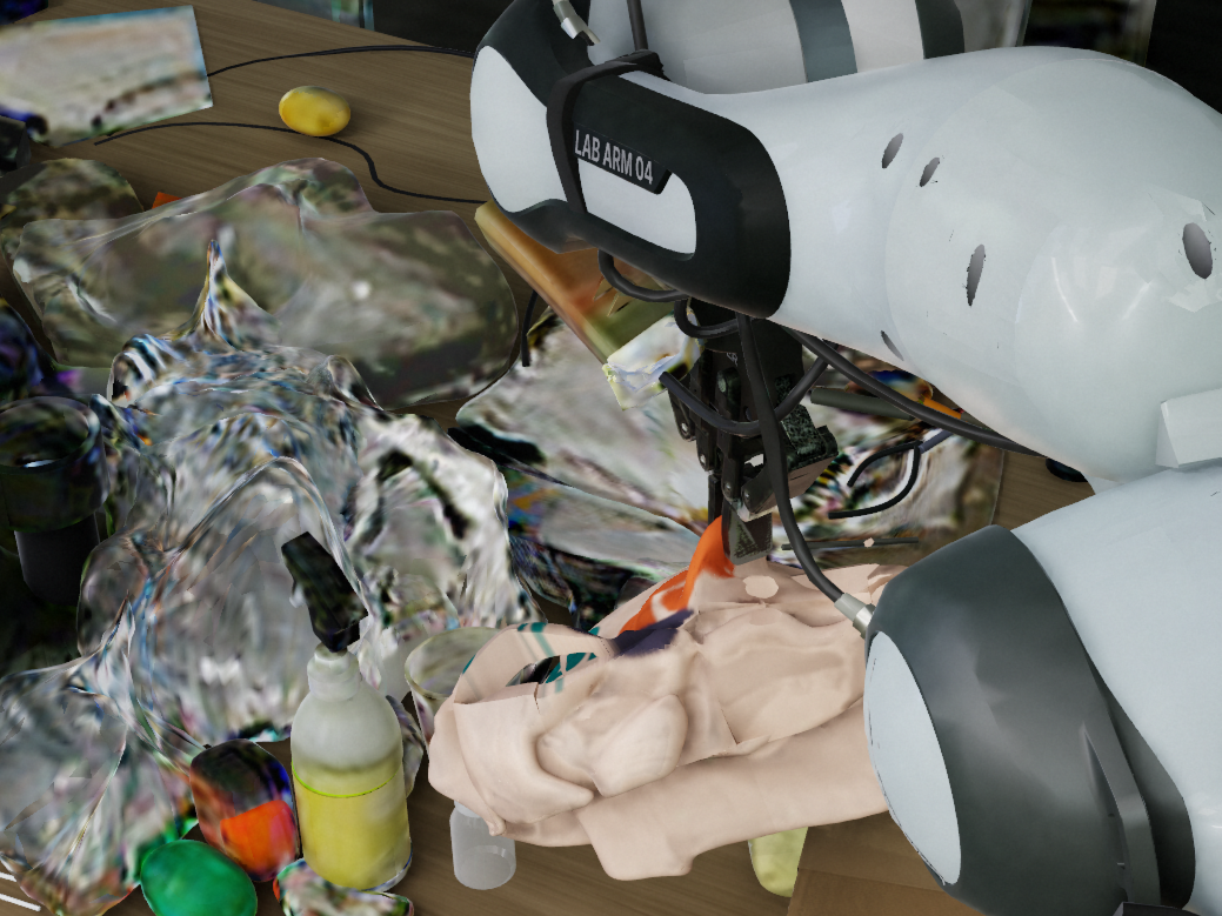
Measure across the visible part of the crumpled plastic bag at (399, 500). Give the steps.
True size ≈ 10.8 cm
Edges: (345, 517), (498, 471)
Apparent size = √((498 − 345)² + (517 − 471)²) = 160 px
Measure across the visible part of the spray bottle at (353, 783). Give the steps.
True size ≈ 6.7 cm
Edges: (295, 789), (404, 778)
Apparent size = √((404 − 295)² + (789 − 778)²) = 110 px
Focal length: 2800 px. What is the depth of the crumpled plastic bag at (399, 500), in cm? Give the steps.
Distance = focal length × true size / apparent size = 2800 × 10.8 / 160 = 189.0 cm
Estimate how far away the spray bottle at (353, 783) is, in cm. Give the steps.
Distance = focal length × true size / apparent size = 2800 × 6.7 / 110 = 170.5 cm
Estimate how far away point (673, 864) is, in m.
1.321
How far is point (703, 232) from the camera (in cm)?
87.6
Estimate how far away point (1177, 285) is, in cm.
71.2
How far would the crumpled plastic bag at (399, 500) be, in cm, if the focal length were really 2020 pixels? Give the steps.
Distance = focal length × true size / apparent size = 2020 × 10.8 / 160 = 136.3 cm
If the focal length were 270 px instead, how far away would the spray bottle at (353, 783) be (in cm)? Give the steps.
Distance = focal length × true size / apparent size = 270 × 6.7 / 110 = 16.4 cm
